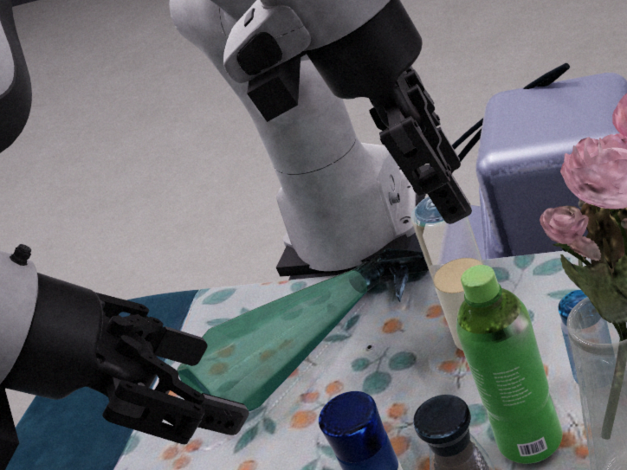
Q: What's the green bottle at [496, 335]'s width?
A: approx. 2.4 inches
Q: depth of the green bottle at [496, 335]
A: approx. 31.8 inches
